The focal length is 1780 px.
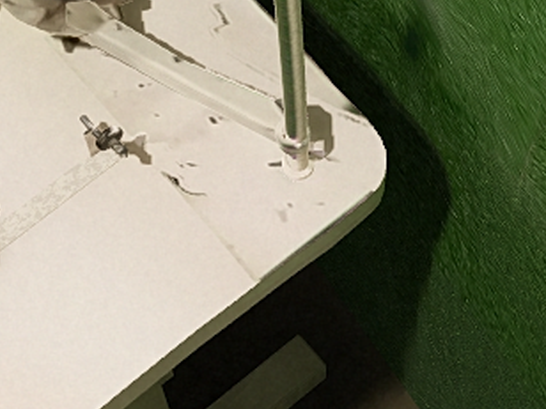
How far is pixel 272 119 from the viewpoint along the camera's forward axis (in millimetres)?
1269

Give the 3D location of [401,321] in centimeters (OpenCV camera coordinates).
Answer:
(13.4, 12.2, 184.9)

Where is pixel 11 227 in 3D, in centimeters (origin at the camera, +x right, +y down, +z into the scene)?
(-19.1, 1.7, 130.4)

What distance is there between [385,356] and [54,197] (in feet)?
2.59

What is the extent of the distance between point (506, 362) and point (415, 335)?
26.5 centimetres

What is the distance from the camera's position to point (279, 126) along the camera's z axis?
4.151 feet

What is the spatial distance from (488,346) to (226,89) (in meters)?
0.44

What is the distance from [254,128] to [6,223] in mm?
197

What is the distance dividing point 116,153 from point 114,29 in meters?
0.10

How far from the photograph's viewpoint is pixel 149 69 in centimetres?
129.0

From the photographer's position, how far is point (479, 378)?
1685 mm

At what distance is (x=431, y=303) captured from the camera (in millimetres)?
1694

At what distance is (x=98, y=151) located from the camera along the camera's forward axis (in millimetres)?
1322

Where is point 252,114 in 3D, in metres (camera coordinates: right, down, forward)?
(-0.014, -0.064, 1.271)

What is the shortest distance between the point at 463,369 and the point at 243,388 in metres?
0.34

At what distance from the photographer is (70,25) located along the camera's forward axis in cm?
130.5

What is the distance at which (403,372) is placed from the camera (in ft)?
6.51

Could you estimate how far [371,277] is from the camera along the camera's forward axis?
1.86 metres
